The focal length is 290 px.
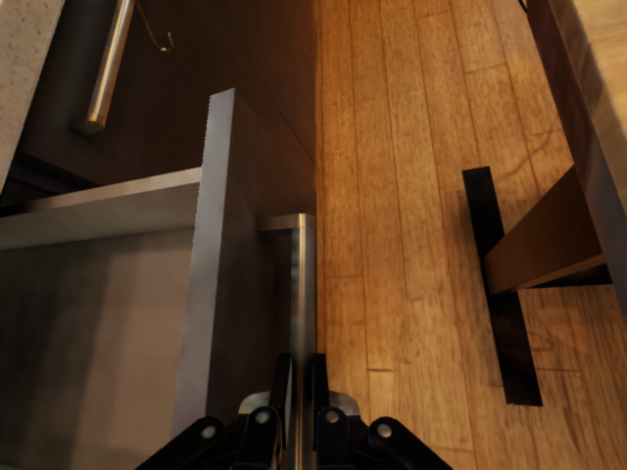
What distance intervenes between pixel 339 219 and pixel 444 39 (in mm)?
822

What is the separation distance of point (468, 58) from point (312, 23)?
640mm

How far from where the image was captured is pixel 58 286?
0.351 m

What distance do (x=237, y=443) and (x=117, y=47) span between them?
37.6 cm

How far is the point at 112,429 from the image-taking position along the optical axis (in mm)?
272

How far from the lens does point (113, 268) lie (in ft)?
1.077

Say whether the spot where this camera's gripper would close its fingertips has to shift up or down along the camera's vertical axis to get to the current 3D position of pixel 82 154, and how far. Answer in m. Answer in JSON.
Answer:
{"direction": "up", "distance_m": 0.153}

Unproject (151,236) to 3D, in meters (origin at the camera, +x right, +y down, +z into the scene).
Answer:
(-0.180, 0.002, 0.322)

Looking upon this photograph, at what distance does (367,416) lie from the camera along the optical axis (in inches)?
34.44

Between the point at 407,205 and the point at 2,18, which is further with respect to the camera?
the point at 407,205

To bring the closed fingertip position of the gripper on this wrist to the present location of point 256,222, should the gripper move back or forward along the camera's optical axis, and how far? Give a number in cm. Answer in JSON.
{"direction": "forward", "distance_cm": 2.7}

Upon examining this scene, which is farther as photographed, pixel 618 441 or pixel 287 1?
pixel 287 1

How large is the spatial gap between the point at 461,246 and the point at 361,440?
928mm

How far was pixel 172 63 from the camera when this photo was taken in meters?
0.424

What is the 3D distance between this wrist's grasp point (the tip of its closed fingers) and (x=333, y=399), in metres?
0.032

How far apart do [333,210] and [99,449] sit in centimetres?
91.8

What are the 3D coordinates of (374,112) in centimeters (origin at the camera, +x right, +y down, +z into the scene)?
(24.3, -48.7, 115.1)

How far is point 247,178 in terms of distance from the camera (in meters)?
0.175

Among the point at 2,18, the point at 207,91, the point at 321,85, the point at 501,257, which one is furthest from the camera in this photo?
the point at 321,85

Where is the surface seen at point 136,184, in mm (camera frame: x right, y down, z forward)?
(-140, -40, 229)

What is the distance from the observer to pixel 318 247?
3.525 ft

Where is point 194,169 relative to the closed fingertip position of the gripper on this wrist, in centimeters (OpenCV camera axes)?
(-8.1, -11.9, 5.9)

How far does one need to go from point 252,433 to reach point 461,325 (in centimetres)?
90.8

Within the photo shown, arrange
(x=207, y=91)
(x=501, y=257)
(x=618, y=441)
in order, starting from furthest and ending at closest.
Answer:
(x=618, y=441), (x=501, y=257), (x=207, y=91)

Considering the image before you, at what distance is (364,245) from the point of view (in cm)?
101.9

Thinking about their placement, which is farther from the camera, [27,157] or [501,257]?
[501,257]

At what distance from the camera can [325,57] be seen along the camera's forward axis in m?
1.311
